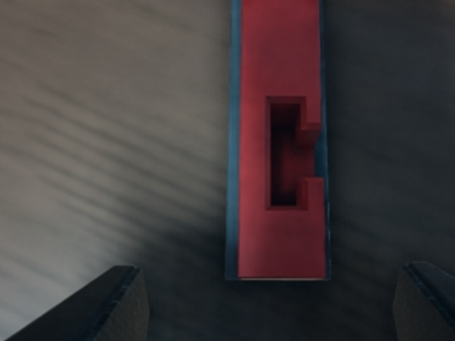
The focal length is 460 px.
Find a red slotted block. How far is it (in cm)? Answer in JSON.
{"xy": [272, 231], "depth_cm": 9.3}
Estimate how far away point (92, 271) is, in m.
0.116
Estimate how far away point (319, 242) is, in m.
0.092
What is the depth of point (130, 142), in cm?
12.4
